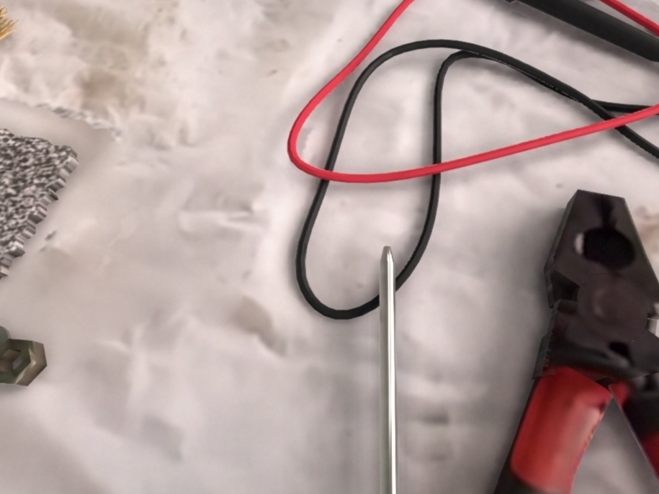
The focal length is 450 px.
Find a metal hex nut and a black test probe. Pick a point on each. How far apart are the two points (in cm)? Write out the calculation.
Metal hex nut: at (28, 349), depth ≈ 14.0 cm
Black test probe: at (559, 9), depth ≈ 19.3 cm
Gap in the image plane ≈ 22.8 cm
Depth gap = 19.3 − 14.0 = 5.3 cm
Total distance = √(gap in the image plane² + depth gap²) = √(22.8² + 5.3²) = 23.4 cm
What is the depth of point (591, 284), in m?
0.141
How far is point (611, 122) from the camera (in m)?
0.170
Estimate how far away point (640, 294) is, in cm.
14.1
